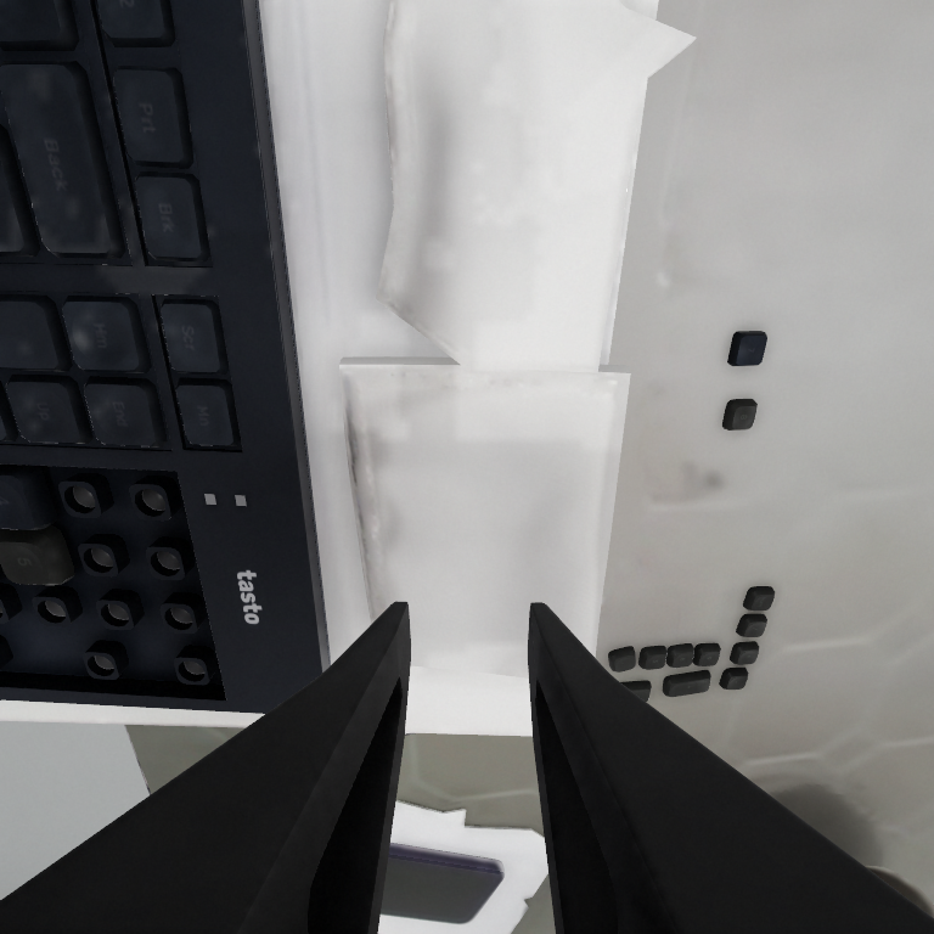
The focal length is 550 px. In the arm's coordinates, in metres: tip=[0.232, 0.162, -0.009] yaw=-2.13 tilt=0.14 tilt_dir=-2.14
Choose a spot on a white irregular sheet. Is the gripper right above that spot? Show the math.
White irregular sheet: at (543, 178)
Where the gripper would land: (451, 528)
Gap right in the image ≈ 0.020 m
Gap up in the image ≈ 0.083 m
Image right, in the arm's axes = (cos(yaw), sin(yaw)) = (cos(-2.13), sin(-2.13)) = (-0.531, -0.848)
Image up, in the arm's axes = (-sin(yaw), cos(yaw)) = (0.848, -0.531)
Move = gap right × image right + gap up × image up = 0.020 × (-0.531, -0.848) + 0.083 × (0.848, -0.531) = (0.060, -0.061) m
Target = tip + move = (0.232, 0.162) + (0.060, -0.061) = (0.292, 0.101) m
Length of the move = √(0.060² + (-0.061)²) = 0.086 m
Lined up (within 0.02 m)? 0.086 ≥ 0.02, so no
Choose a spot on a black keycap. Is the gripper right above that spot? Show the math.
Black keycap: at (735, 414)
Where the gripper would land: (451, 528)
Gap right in the image ≈ 0.175 m
Gap up in the image ≈ -0.029 m (as if seen from straight overhead; perspective puts the point's pixel above the landing spot)
Image right, in the arm's axes = (cos(yaw), sin(yaw)) = (cos(-2.13), sin(-2.13)) = (-0.531, -0.848)
Image up, in the arm's axes = (-sin(yaw), cos(yaw)) = (0.848, -0.531)
Move = gap right × image right + gap up × image up = 0.175 × (-0.531, -0.848) + (-0.029) × (0.848, -0.531) = (-0.118, -0.133) m
Target = tip + move = (0.232, 0.162) + (-0.118, -0.133) = (0.114, 0.029) m
Length of the move = √((-0.118)² + (-0.133)²) = 0.178 m
Lined up (within 0.02 m)? 0.178 ≥ 0.02, so no
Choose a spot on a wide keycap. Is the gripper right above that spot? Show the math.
Wide keycap: at (671, 686)
Where the gripper would land: (451, 528)
Gap right in the image ≈ 0.173 m
Gap up in the image ≈ -0.240 m
Image right, in the arm's axes = (cos(yaw), sin(yaw)) = (cos(-2.13), sin(-2.13)) = (-0.531, -0.848)
Image up, in the arm's axes = (-sin(yaw), cos(yaw)) = (0.848, -0.531)
Move = gap right × image right + gap up × image up = 0.173 × (-0.531, -0.848) + (-0.240) × (0.848, -0.531) = (-0.295, -0.019) m
Target = tip + move = (0.232, 0.162) + (-0.295, -0.019) = (-0.063, 0.143) m
Length of the move = √((-0.295)² + (-0.019)²) = 0.296 m
Lined up (within 0.02 m)? 0.296 ≥ 0.02, so no
